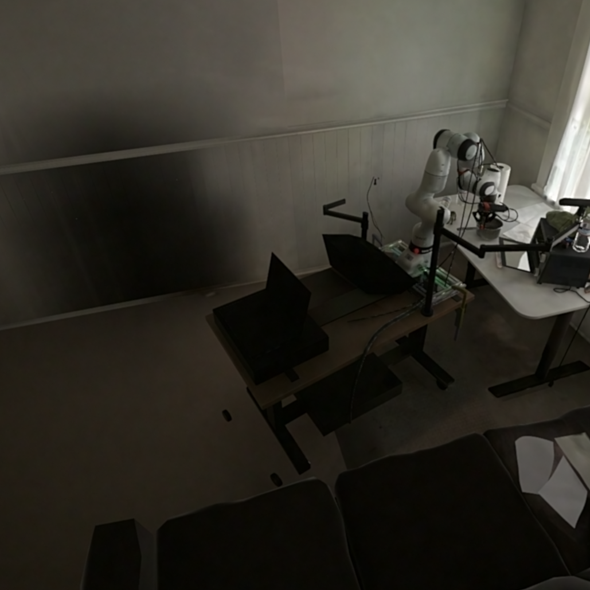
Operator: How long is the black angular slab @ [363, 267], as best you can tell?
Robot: Roughly 0.52 m at its longest.
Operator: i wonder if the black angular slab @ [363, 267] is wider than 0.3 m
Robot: No
